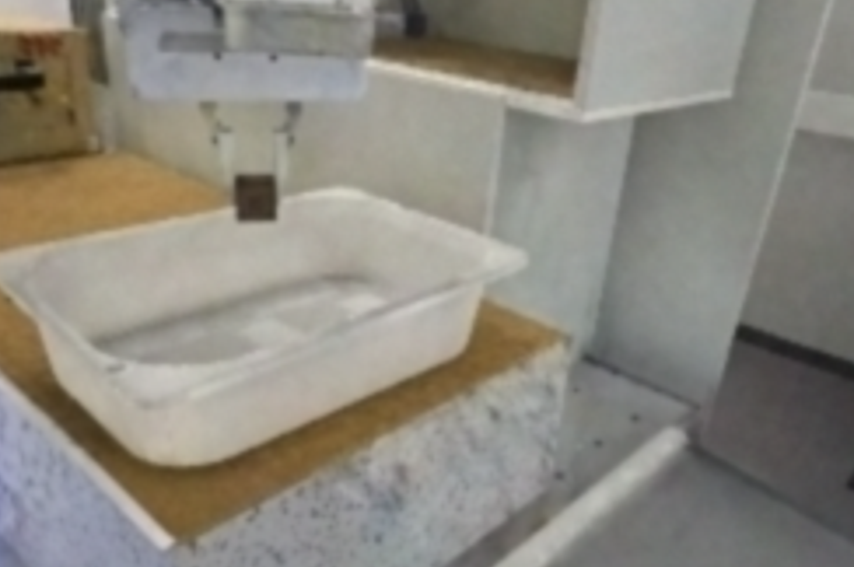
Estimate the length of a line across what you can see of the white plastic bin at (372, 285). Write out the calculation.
True size: about 36.0 cm
Edges: (52, 367), (482, 285)
Size in pixels = sqrt((482 - 52)^2 + (367 - 285)^2) = 438 px
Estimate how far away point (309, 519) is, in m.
0.579
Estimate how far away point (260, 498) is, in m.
0.531
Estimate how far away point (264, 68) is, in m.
0.639
